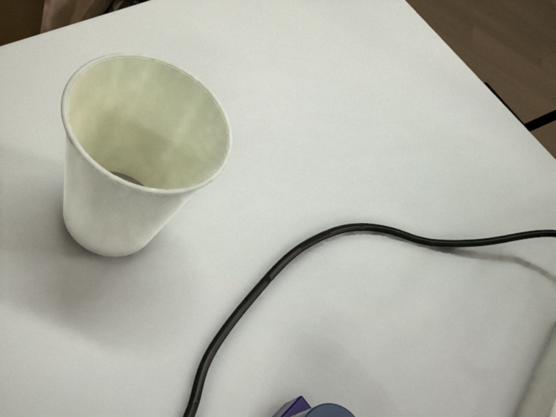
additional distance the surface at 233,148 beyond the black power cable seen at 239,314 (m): 0.08
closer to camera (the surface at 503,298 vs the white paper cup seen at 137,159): white paper cup seen at 137,159
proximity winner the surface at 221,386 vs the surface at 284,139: surface at 221,386
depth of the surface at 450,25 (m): 2.18
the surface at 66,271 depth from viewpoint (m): 0.35
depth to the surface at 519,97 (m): 2.14
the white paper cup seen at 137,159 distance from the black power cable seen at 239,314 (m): 0.12
